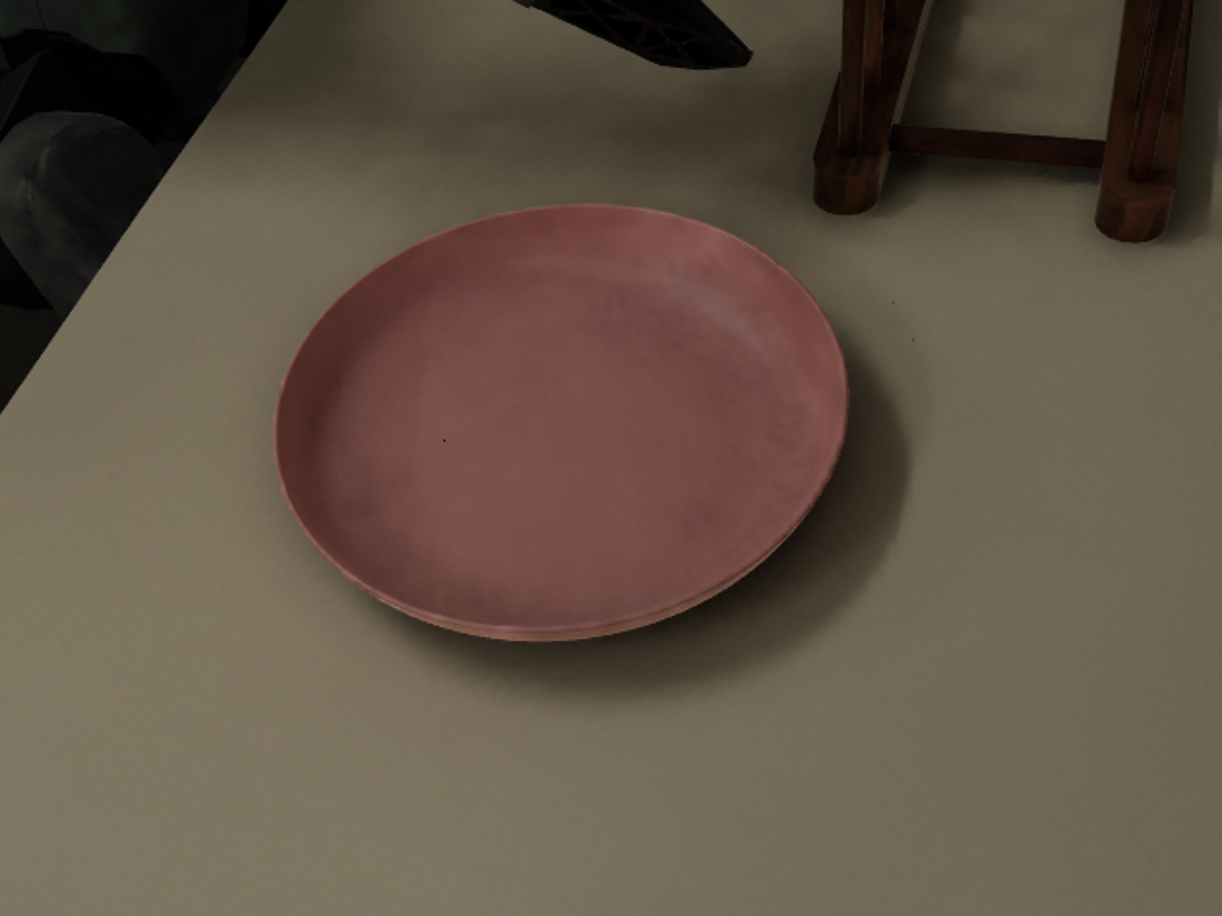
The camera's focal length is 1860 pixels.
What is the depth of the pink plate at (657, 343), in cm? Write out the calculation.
True size: about 19.2 cm
Opposite edges: (273, 422), (847, 422)
Size in the image = 847 - 273 = 574 px
Distance = focal length * true size / size in the image = 1860 * 19.2 / 574 = 62.2 cm
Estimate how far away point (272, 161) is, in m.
0.76
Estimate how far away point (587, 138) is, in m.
0.74
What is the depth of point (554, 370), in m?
0.66
